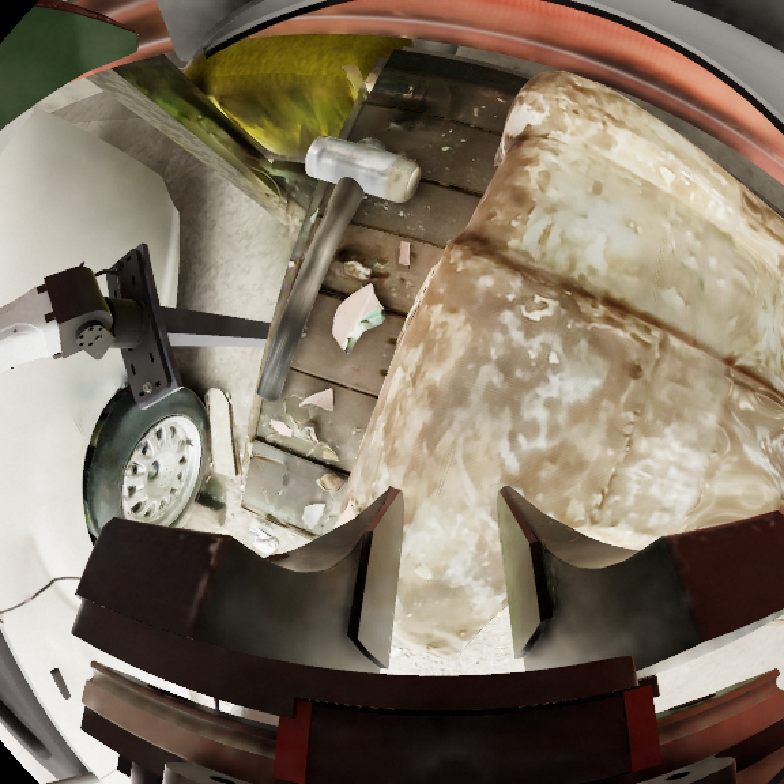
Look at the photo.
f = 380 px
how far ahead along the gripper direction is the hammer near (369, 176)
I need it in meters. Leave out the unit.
0.313

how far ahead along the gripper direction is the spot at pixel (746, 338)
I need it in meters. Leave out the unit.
0.096

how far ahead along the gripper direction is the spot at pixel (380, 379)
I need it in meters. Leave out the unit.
0.230

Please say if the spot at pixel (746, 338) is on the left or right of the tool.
right

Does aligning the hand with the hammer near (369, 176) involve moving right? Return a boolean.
false

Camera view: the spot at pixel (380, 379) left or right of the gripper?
left

